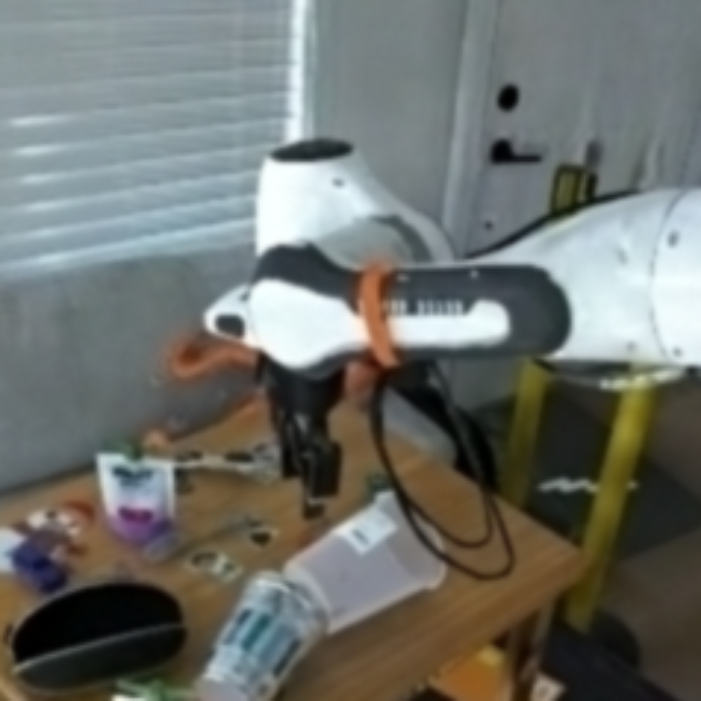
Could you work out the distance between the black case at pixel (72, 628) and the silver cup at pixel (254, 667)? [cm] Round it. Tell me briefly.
roughly 21 cm
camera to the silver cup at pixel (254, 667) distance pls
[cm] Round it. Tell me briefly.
I'd say 87 cm.
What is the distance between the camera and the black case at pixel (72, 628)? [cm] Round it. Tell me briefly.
97 cm from the camera.
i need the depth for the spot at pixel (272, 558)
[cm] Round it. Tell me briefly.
Roughly 111 cm.
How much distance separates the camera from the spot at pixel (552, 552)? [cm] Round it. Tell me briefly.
Looks like 114 cm.
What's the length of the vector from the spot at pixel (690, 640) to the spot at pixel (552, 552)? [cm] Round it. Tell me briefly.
141 cm or so.
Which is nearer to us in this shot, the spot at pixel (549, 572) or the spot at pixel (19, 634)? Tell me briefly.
The spot at pixel (19, 634), I think.
